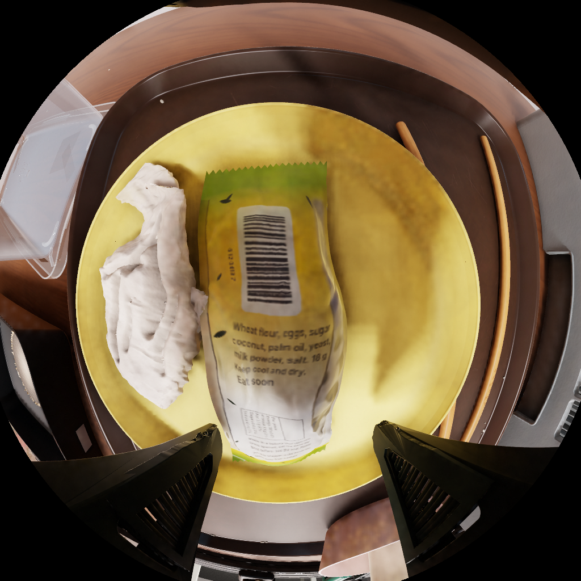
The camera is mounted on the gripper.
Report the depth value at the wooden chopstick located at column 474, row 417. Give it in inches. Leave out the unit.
3.6
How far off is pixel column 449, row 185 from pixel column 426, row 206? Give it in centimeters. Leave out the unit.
3.9
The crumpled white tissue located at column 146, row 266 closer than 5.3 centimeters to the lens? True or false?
False.
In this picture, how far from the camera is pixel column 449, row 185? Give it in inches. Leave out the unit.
3.4
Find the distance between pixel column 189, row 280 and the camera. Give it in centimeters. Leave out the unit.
7.4
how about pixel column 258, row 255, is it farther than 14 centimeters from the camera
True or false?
False.
